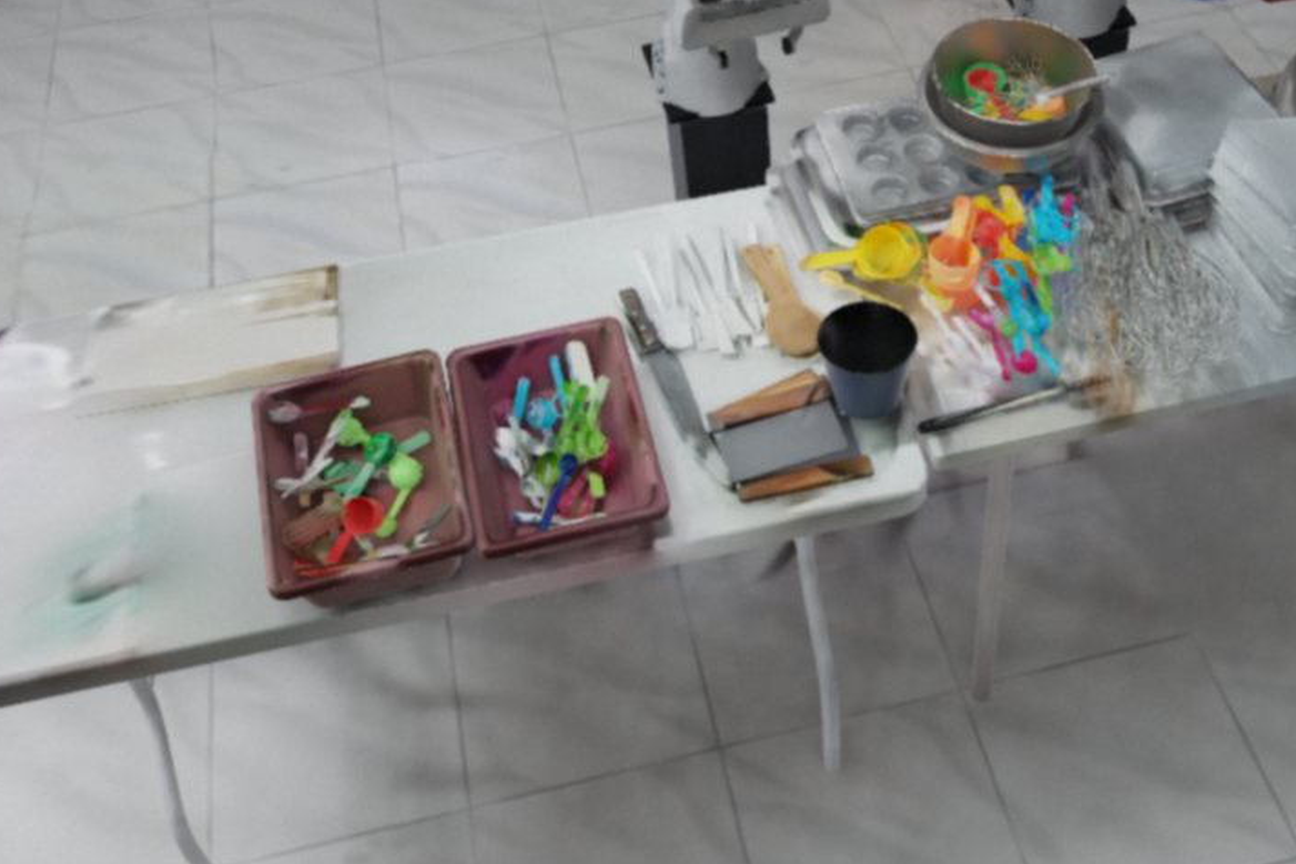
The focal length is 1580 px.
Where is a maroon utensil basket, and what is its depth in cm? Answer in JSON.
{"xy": [313, 439], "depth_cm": 204.0}
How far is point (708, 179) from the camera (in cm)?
254.7
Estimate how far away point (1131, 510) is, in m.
2.807
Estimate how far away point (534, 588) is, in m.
1.905
